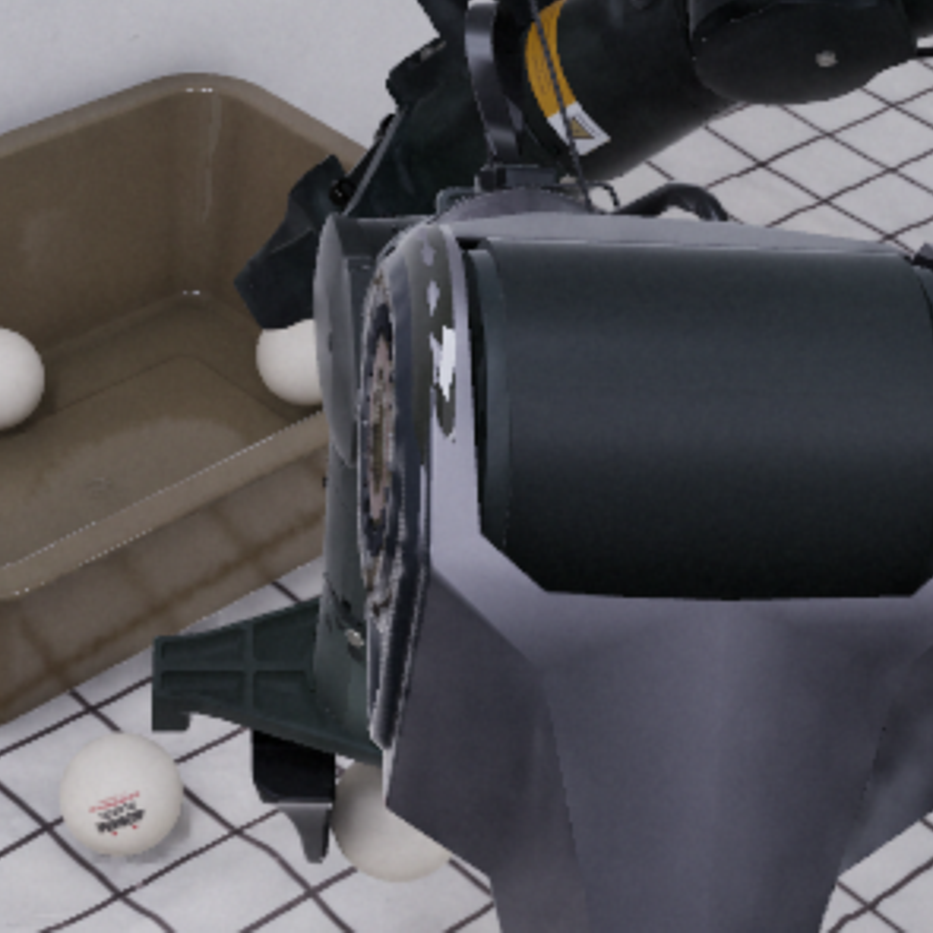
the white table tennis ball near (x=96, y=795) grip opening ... 1.6 inches.
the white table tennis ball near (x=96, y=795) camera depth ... 38.8 inches.
